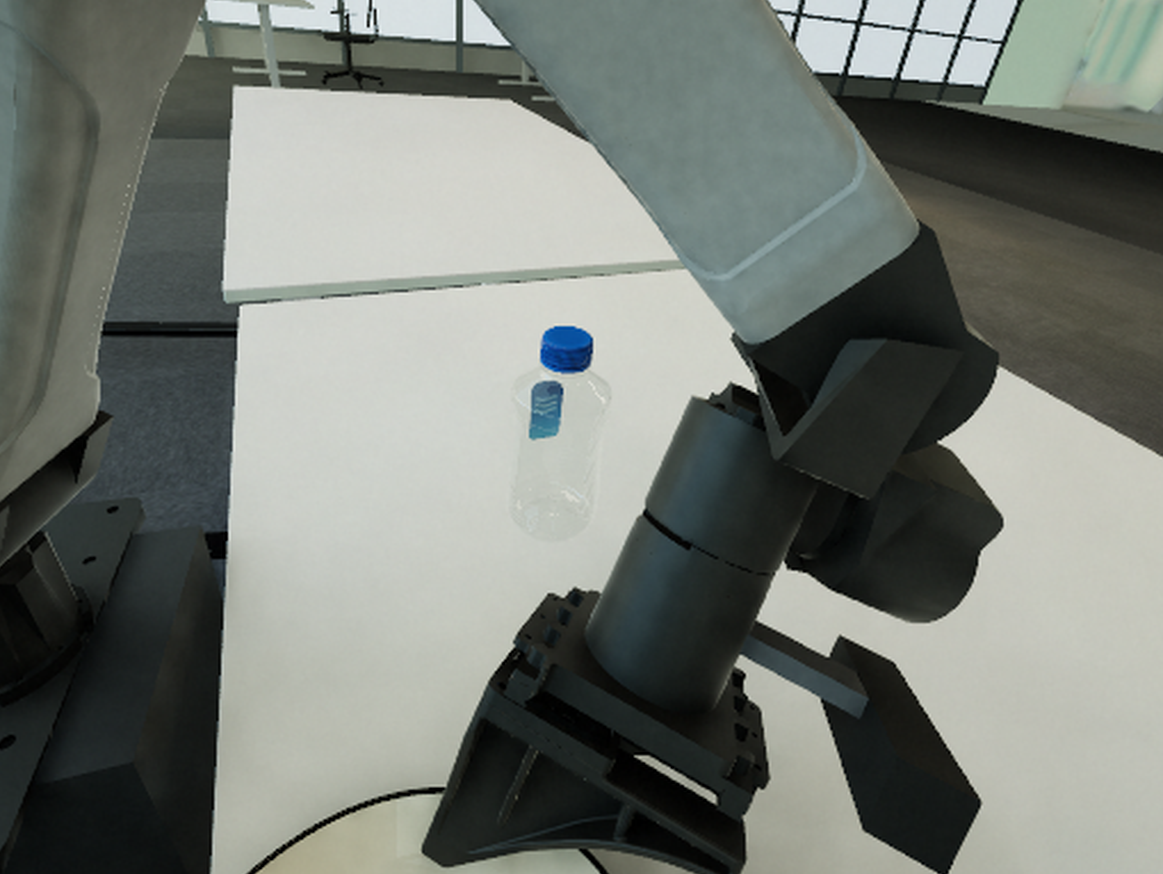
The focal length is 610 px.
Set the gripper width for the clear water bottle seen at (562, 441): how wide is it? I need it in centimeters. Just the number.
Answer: 5.7
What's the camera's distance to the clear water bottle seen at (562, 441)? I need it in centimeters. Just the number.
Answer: 36.9
